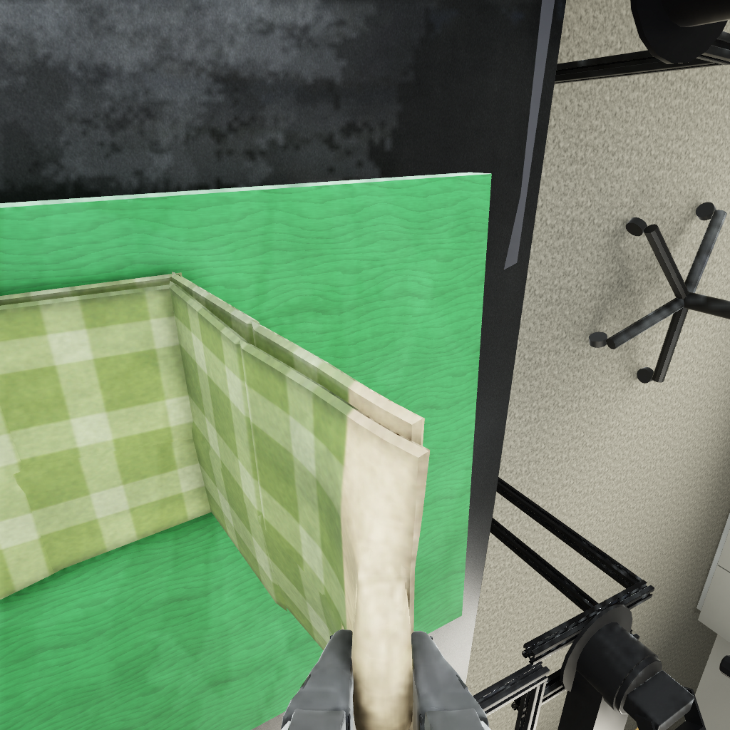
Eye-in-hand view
Query: the point at (292, 418) further than 200 mm from cam
Options: Yes | No
Result: No
Query: the green plaid cloth at (182, 423) further than 600 mm from cam
Options: No | Yes
Result: No
Query: the point at (31, 721) further than 500 mm from cam
Options: Yes | No
Result: No
Query: the point at (457, 701) further than 50 mm from cam
Options: No | Yes
Result: Yes
Query: the point at (574, 333) further than 1000 mm from cam
Options: Yes | No
Result: Yes
Query: the point at (211, 285) further than 200 mm from cam
Options: No | Yes
Result: Yes
